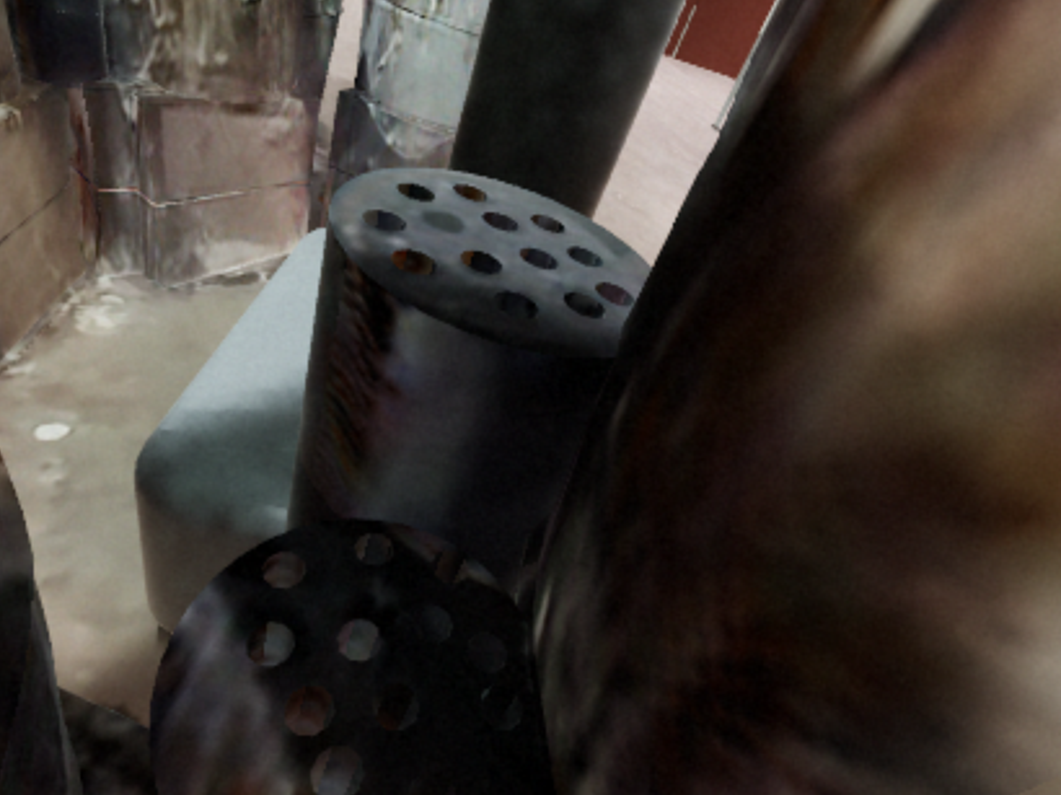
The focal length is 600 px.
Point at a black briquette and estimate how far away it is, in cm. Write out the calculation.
Pixel: (275, 731)
Edge pixels: (153, 690), (532, 690)
Size in the image = 532 - 153 = 379 px
Physical size ≈ 9.1 cm
Distance from the camera = focal length × physical size / size in the image = 600 × 9.1 / 379 = 14.4 cm
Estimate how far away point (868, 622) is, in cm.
6.2
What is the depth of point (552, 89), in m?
0.403
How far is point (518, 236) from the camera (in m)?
0.196
